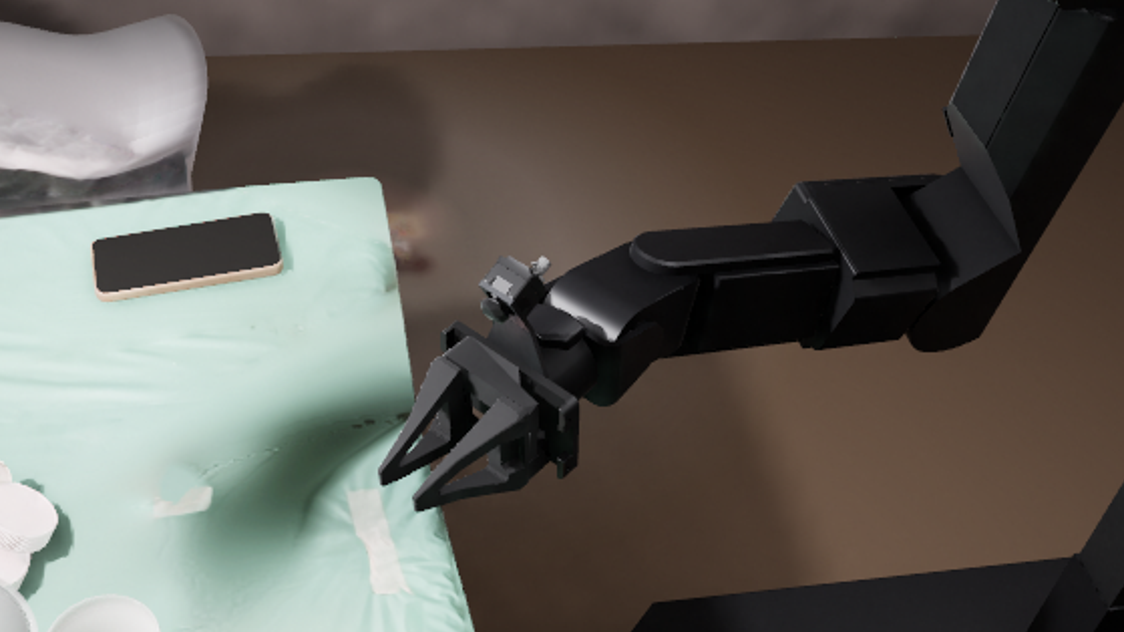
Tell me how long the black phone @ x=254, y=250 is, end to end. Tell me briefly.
About 157 mm, I think.

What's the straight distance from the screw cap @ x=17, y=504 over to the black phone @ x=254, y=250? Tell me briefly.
Close to 324 mm.

